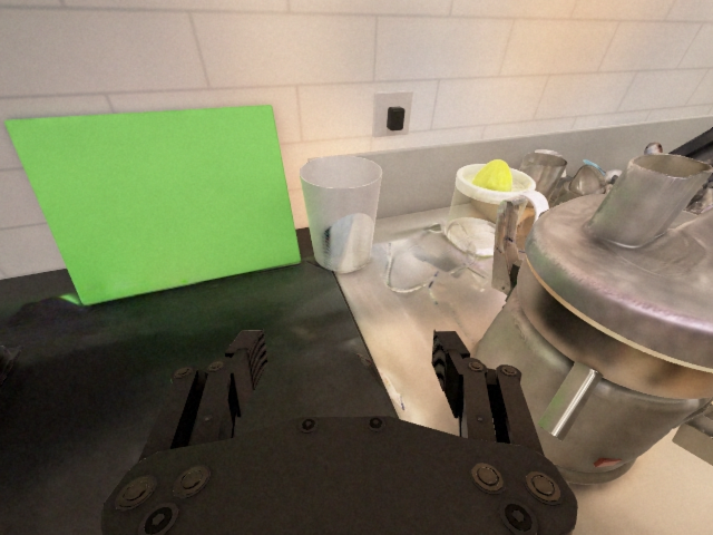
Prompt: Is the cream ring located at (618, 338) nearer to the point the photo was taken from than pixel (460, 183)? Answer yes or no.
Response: yes

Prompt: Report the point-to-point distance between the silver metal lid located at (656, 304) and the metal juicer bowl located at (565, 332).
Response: around 6.7 centimeters

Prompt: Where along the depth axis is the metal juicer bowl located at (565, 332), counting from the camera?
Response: around 25.1 centimeters

